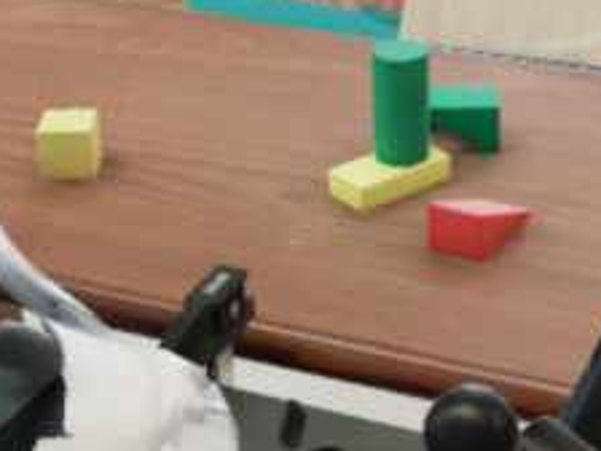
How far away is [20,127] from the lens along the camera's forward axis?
1.081 m

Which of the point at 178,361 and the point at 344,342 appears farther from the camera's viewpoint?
the point at 344,342

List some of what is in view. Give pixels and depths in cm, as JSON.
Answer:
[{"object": "green cylinder", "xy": [398, 111], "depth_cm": 96.2}, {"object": "red wedge block", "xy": [470, 221], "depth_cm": 90.6}]

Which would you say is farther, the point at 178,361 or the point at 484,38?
the point at 484,38

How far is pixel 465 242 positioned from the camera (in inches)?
35.95

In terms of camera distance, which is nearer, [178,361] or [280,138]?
[178,361]

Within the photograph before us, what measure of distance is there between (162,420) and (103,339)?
87 mm

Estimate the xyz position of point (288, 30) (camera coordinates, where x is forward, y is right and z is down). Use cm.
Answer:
(119.5, -0.8, -12.5)

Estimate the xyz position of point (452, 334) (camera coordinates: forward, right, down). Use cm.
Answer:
(85.7, 7.0, 5.0)

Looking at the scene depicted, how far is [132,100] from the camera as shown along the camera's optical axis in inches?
43.62

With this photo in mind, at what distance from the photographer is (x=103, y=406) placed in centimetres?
55.3

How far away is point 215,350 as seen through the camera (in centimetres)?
83.1

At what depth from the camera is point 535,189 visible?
3.224 feet

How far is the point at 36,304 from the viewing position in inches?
25.16

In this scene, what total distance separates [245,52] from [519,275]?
32.7 centimetres

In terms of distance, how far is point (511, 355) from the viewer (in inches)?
33.00

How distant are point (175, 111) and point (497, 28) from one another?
0.767 feet

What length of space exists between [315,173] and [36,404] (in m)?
0.457
